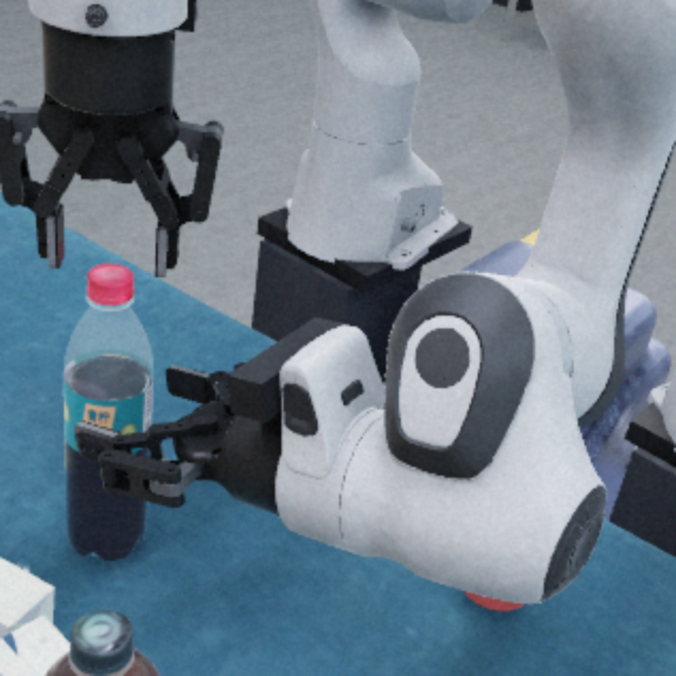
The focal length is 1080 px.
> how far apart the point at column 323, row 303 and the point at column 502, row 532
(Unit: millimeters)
695mm
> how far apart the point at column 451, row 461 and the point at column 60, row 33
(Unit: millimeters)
314mm
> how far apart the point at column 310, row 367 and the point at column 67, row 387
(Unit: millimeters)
211mm
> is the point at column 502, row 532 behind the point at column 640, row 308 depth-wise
No
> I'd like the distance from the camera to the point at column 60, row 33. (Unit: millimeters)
588mm
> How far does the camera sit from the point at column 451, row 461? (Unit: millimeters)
572mm
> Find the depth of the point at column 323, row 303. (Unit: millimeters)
1240mm
